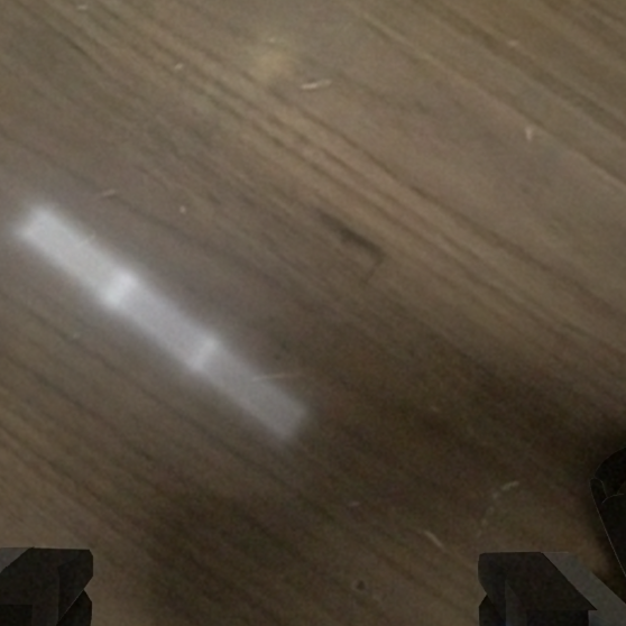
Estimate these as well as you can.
<question>The spot at pixel [247, 454], left of the hand or right of it?</question>
<answer>left</answer>
<question>Is the spot at pixel [463, 495] right of the gripper or left of it?</question>
<answer>right</answer>
<question>Robot, how far up or down in your own frame do you need to shift to line up with the spot at pixel [247, 454] (millimetres)? Spell it out.</question>
<answer>up: seven millimetres</answer>
<question>What's the approach-axis offset to the spot at pixel [247, 454] from the fingertips (millimetres)? Spell it out.</question>
<answer>forty-seven millimetres</answer>
